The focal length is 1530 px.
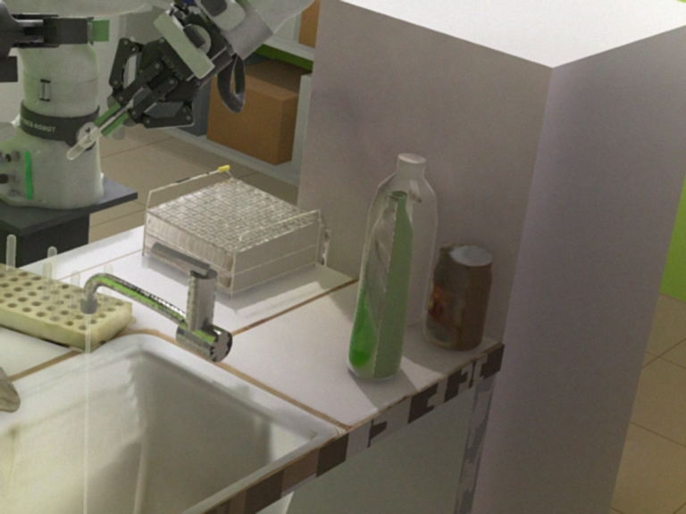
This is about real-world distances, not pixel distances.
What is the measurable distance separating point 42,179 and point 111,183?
15.4cm

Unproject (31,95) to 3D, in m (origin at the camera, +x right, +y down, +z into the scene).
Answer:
(-0.460, -0.238, 2.256)

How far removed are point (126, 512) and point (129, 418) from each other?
0.128 metres

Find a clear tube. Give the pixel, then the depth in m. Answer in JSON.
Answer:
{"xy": [87, 139], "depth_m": 1.792}

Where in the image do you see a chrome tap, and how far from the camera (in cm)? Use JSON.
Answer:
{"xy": [199, 332], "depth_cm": 152.9}

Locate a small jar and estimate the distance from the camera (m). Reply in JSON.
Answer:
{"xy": [456, 323], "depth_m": 2.006}

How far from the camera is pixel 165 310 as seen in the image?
5.116 feet

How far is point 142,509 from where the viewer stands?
193.6 centimetres

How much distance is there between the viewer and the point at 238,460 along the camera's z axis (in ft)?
6.071

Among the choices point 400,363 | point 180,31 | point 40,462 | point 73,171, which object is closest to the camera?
point 180,31

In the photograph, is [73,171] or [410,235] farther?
[73,171]

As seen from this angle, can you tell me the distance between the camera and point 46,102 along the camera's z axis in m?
2.247

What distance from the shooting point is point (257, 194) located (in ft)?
7.366

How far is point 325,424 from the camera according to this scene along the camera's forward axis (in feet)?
5.943

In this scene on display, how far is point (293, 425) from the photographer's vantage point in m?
1.807

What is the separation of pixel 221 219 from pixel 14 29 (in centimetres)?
66.5

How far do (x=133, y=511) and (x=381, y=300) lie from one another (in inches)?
16.53

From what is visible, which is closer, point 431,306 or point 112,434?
point 112,434

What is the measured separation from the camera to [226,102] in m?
1.881

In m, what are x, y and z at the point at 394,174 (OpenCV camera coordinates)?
(0.068, -0.110, 2.030)

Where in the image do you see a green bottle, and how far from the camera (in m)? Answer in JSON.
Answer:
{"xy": [387, 253], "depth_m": 1.855}
